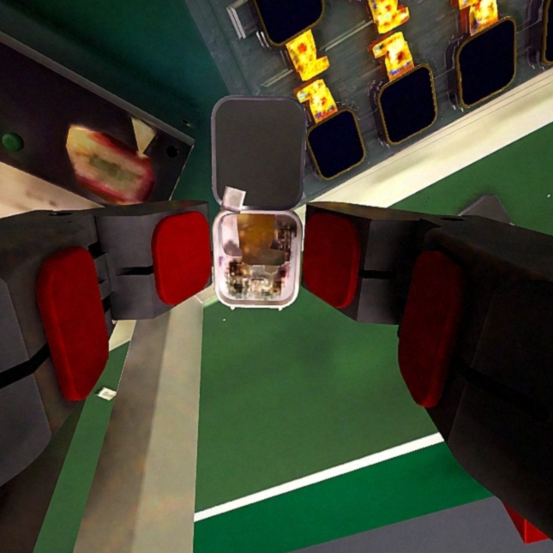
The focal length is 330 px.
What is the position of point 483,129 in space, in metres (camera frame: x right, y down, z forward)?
(0.149, -0.106, 0.254)

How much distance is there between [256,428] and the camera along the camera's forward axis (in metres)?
0.462

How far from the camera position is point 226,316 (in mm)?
327

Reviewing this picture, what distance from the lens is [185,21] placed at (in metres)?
0.191

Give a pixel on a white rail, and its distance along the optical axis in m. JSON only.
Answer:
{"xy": [538, 113], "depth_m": 0.254}

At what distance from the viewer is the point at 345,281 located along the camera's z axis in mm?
109

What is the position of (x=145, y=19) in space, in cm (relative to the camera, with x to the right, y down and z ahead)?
(-7.4, -14.4, 18.8)

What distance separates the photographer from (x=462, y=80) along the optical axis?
0.726 ft

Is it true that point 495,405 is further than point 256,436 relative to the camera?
No

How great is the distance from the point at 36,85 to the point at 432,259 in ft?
0.520

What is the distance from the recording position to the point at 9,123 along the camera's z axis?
13.5 cm

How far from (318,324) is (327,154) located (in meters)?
0.181

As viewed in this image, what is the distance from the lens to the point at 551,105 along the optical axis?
0.828ft

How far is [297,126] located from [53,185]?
0.382 ft

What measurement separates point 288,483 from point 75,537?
46.9cm

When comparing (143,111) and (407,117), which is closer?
(143,111)

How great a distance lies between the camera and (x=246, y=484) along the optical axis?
573 mm

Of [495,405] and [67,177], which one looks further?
[67,177]

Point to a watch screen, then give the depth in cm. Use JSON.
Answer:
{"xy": [492, 43], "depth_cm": 21.2}
